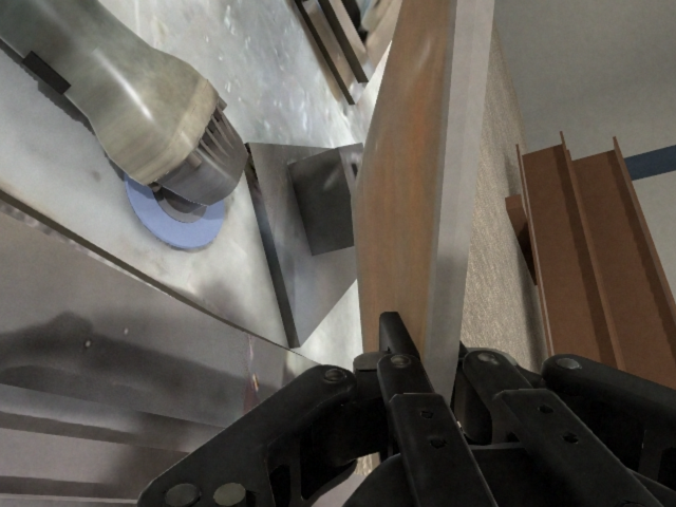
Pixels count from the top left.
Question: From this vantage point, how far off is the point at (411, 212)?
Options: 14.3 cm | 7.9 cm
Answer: 14.3 cm

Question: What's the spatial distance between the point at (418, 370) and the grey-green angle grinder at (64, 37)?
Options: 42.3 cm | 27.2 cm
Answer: 27.2 cm

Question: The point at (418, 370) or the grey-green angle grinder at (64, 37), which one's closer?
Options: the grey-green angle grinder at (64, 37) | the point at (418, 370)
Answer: the point at (418, 370)

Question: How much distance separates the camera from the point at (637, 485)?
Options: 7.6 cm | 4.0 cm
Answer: 7.6 cm

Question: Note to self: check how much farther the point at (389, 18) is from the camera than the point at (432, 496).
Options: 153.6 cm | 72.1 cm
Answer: 72.1 cm

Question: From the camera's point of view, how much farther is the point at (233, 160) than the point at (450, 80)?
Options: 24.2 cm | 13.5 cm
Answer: 24.2 cm

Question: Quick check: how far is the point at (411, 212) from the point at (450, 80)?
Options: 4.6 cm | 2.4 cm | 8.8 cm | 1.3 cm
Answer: 4.6 cm

